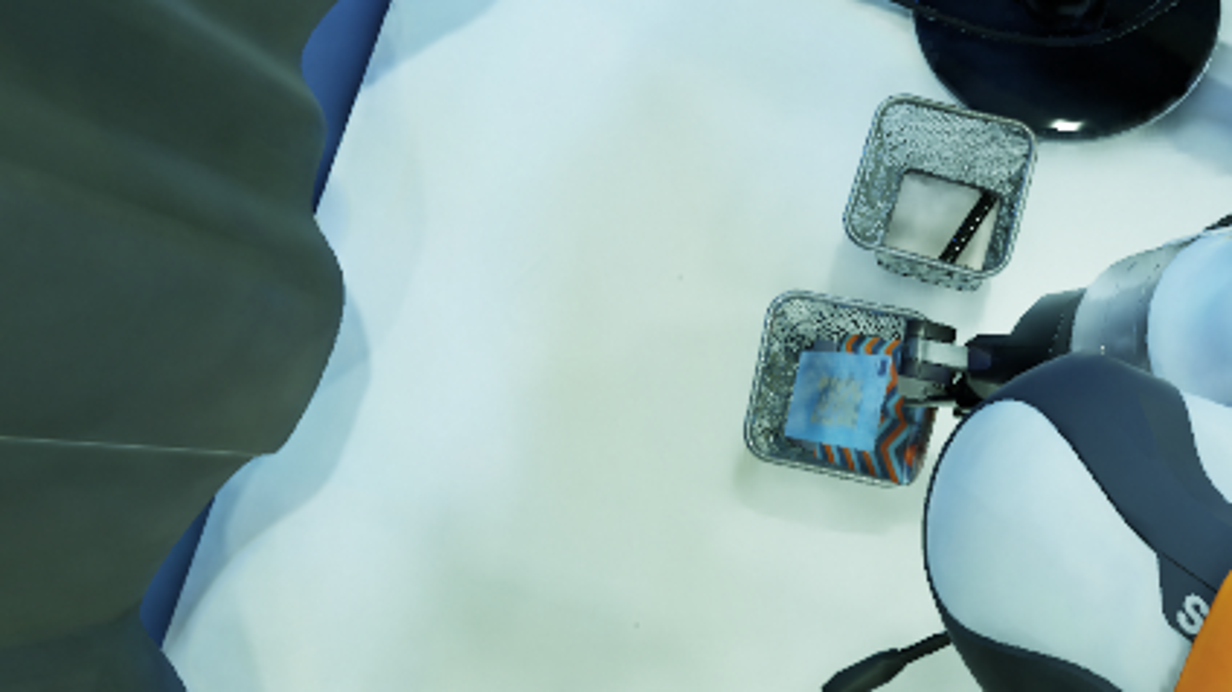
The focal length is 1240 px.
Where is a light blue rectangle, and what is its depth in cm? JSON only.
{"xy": [855, 385], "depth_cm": 72.4}
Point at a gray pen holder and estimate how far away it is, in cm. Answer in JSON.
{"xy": [902, 231], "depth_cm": 82.4}
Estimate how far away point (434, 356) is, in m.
0.855
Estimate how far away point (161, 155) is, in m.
0.598
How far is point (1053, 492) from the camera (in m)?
0.312
